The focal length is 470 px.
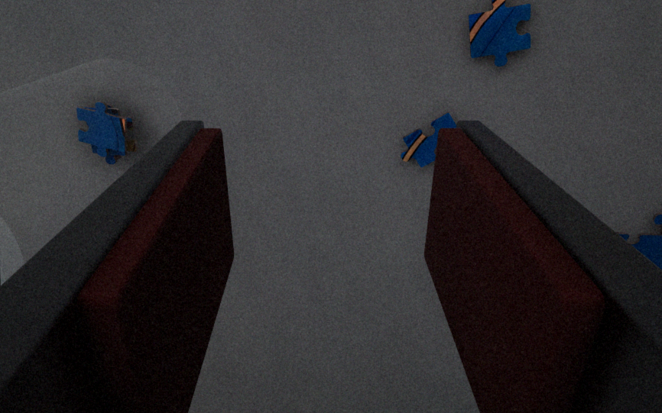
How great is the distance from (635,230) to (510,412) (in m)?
0.187

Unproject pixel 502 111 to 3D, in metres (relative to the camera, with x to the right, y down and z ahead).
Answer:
(0.065, -0.036, 0.181)

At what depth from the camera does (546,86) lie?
174 millimetres

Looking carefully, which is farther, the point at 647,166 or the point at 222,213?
the point at 647,166

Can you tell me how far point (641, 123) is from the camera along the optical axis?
0.176 metres

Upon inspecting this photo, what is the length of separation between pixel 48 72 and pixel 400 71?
146 millimetres

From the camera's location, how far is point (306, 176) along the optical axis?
20.4cm

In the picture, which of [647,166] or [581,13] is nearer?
[581,13]

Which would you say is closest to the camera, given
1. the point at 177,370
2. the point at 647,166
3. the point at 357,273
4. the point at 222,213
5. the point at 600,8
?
the point at 177,370

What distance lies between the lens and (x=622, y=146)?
7.13 inches

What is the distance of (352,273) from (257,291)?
0.164 feet

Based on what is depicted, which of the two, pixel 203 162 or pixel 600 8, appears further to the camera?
pixel 600 8

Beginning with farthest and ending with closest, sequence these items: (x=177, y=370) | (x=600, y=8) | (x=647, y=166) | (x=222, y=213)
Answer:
(x=647, y=166), (x=600, y=8), (x=222, y=213), (x=177, y=370)

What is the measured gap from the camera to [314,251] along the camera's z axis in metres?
0.222

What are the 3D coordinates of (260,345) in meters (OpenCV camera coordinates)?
(-0.039, 0.076, 0.256)

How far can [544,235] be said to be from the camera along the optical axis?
0.140 feet

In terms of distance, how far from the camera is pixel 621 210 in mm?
193

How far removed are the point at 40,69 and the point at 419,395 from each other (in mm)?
243

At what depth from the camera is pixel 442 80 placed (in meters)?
0.178

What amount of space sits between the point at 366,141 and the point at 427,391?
0.480ft

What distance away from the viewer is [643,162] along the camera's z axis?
0.183 meters

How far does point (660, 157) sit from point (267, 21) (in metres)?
0.158

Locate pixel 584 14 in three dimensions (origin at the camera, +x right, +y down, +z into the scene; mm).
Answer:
(86, -66, 162)
